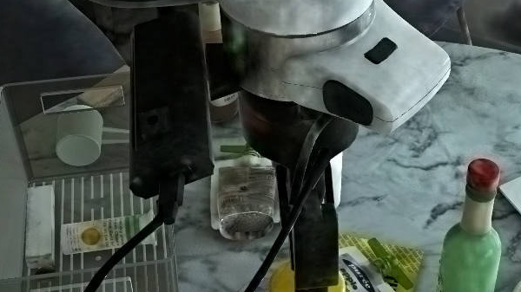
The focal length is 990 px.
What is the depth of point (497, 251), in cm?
82.2
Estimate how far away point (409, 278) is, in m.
0.923
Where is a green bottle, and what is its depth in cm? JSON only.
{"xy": [471, 259], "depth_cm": 81.4}
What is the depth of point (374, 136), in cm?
108.4
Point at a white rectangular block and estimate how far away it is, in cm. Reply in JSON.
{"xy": [39, 234], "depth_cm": 93.6}
